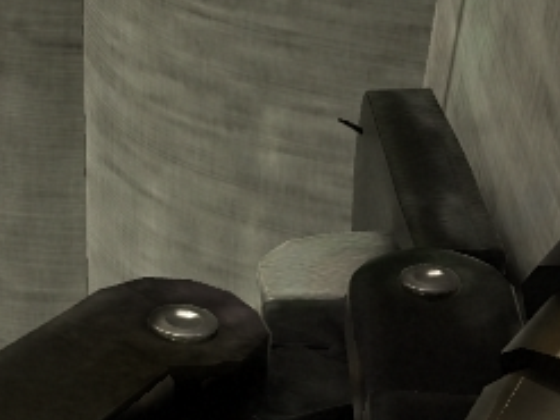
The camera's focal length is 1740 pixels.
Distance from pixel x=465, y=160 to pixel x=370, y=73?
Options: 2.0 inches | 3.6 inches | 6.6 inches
3.6 inches
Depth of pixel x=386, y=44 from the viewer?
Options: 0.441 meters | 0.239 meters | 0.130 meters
0.239 meters
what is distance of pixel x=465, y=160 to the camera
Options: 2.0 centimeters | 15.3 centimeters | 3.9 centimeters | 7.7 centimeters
15.3 centimeters
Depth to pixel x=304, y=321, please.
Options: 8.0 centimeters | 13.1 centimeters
13.1 centimeters
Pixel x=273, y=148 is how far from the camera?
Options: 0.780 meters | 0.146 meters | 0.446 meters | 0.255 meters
0.255 meters
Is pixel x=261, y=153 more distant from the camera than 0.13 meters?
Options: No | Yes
Yes
